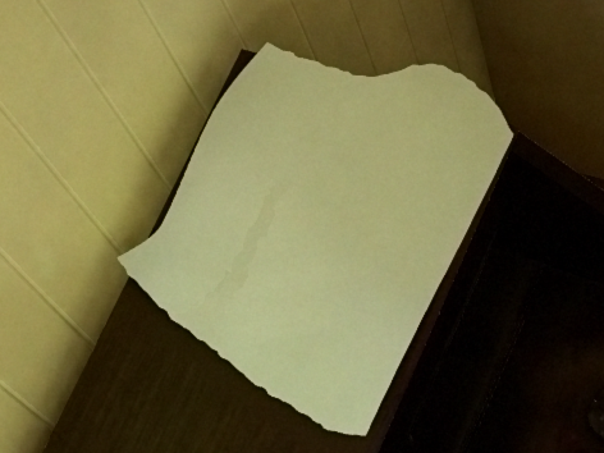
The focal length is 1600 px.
Question: Compute the depth of the surface at <558, 361> in camera coordinates. [centimetres] No need to be exact. Tell me briefly.
Answer: About 157 centimetres.

Question: Compute the depth of the white paper sheet located at <270, 237> in camera coordinates. [centimetres] No need to be exact. Tell me briefly.
Answer: About 140 centimetres.

Question: Compute the depth of the surface at <413, 269> in camera coordinates. [centimetres] No need to be exact. Tell me briefly.
Answer: About 136 centimetres.

Question: Compute the depth of the surface at <352, 127> in camera coordinates. [centimetres] No need to be exact. Tell me briefly.
Answer: About 143 centimetres.

